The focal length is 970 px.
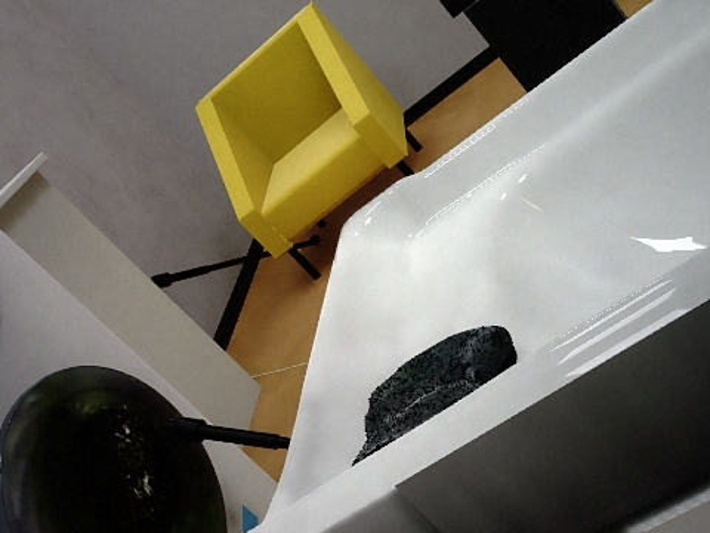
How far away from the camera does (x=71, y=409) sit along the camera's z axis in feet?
5.912

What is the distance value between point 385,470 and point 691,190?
0.409m

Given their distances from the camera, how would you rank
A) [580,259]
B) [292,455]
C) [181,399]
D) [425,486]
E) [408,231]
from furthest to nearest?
1. [181,399]
2. [408,231]
3. [580,259]
4. [292,455]
5. [425,486]

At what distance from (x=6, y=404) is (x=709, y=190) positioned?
1373mm

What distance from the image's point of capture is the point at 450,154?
85.8 centimetres

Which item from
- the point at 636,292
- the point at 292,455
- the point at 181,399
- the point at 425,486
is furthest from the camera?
the point at 181,399

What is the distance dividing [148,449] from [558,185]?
131.0 centimetres

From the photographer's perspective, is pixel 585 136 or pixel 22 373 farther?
pixel 22 373

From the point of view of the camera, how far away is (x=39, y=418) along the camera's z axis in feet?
5.703

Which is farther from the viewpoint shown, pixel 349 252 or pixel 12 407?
pixel 12 407

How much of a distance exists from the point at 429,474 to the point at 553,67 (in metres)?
0.839

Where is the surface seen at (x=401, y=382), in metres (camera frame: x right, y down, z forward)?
(0.029, 0.072, 0.601)

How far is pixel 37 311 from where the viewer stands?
6.237ft

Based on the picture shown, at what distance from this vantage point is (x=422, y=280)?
0.775 meters

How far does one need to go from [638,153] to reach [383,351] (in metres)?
0.259

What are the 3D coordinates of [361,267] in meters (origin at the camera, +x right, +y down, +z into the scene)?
(0.006, 0.001, 0.815)

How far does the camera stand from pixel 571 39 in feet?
3.807

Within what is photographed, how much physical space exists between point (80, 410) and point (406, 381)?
1.348m

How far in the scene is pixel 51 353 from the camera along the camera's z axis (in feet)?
6.151

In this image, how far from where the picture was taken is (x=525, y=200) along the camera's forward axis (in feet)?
2.591

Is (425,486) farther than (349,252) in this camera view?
No

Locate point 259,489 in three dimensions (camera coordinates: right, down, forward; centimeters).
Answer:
(-21.0, 49.0, 213.9)

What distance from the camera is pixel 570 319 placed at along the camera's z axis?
2.238 ft
